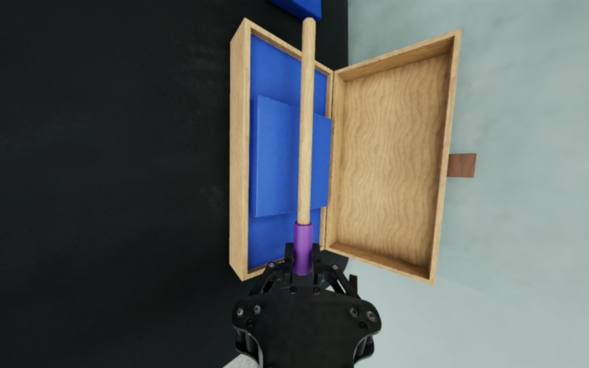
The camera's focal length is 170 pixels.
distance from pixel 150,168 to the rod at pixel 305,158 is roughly 142 mm
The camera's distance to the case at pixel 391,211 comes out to 227 mm.
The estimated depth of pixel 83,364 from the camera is 141 mm.
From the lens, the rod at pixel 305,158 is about 154 mm away.
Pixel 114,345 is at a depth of 151 mm.
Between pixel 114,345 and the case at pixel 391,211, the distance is 317 mm.
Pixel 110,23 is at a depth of 134 mm.
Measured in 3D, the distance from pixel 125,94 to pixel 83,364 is 227 mm.
